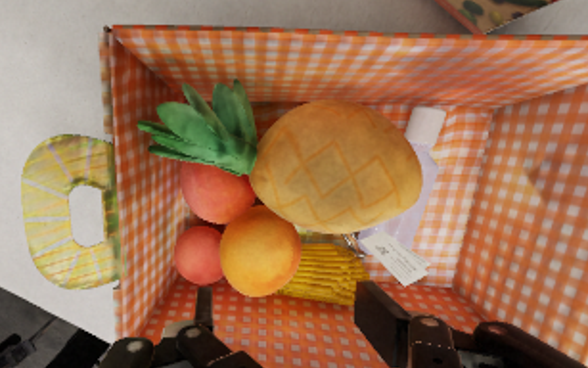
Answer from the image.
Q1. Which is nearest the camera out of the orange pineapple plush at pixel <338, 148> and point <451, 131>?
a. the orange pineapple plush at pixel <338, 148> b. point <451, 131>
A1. a.

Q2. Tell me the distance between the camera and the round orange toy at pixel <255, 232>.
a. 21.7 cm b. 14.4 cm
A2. a.

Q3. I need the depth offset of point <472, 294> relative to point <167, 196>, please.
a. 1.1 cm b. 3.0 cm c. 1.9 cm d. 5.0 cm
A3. d.

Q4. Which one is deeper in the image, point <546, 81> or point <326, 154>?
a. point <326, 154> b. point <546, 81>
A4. b.

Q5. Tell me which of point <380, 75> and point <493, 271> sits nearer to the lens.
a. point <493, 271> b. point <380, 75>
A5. b.

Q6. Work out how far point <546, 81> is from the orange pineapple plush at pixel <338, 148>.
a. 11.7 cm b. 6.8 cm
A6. a.

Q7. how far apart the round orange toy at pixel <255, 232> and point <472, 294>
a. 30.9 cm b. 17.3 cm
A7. b.

